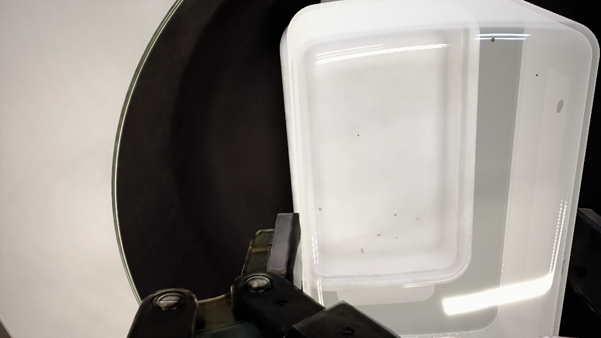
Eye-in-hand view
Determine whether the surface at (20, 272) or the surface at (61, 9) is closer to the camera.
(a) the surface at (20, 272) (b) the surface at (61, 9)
b
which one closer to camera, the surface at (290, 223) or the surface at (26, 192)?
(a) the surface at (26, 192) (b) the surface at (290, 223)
b
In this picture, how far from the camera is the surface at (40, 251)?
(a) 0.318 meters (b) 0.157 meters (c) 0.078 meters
a
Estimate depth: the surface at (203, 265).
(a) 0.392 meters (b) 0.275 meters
b
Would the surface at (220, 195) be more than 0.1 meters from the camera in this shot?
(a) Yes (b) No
a
